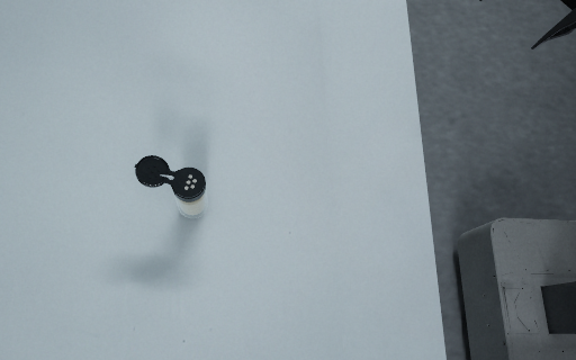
nearer of pixel column 223, row 271 and pixel column 340, row 5 = pixel column 223, row 271
pixel column 268, row 223 ↔ the seasoning shaker bottle at column 195, row 206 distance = 0.110 meters
Euclidean distance pixel column 340, row 5 to pixel column 356, row 291 = 0.456 meters
farthest of pixel column 496, row 344 and the seasoning shaker bottle at column 195, row 206 = pixel column 496, row 344
farthest of pixel column 268, row 223 and pixel column 572, row 349 = pixel column 572, row 349
3D dist pixel column 223, row 271 to pixel column 496, row 344 = 0.951 meters
